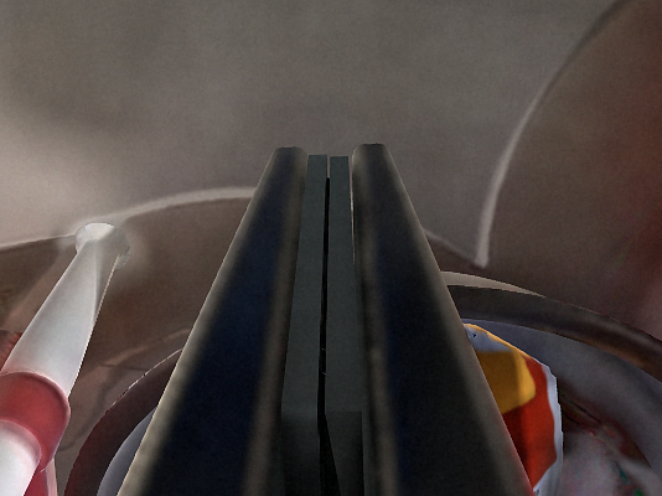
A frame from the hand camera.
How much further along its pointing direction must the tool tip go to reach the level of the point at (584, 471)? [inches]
10.1 inches
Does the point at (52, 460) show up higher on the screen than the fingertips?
no
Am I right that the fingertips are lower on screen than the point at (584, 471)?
no
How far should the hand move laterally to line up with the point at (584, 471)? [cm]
right: 13.4 centimetres
